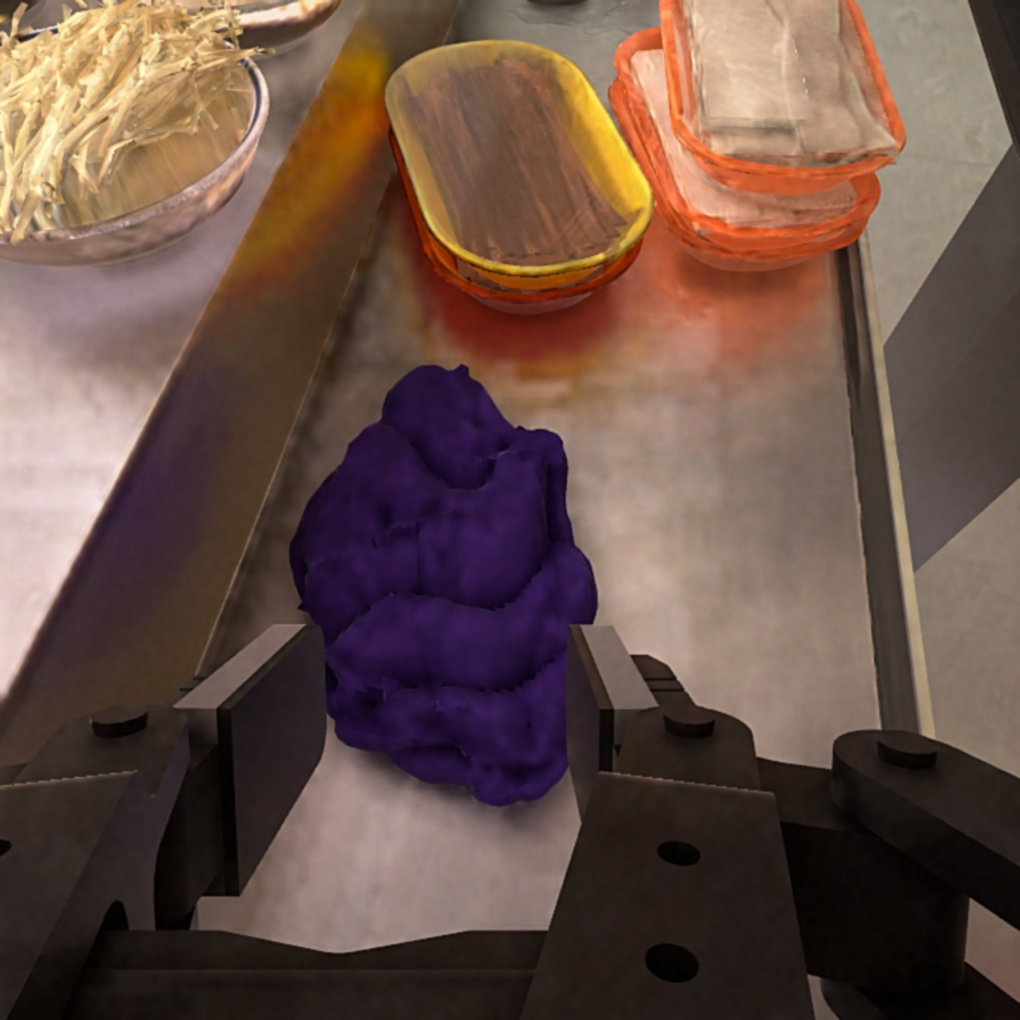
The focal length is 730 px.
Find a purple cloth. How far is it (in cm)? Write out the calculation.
Pixel: (415, 521)
Endpoints: (312, 621), (586, 557)
Span in the image = √((586 - 312)² + (621 - 557)²) = 281 px
Physical span ≈ 11.0 cm
Distance from the camera = focal length · physical span / span in the image = 730 · 11.0 / 281 = 28.6 cm
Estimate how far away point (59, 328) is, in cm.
26.5
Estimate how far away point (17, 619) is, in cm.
20.8
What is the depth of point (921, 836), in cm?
5.7
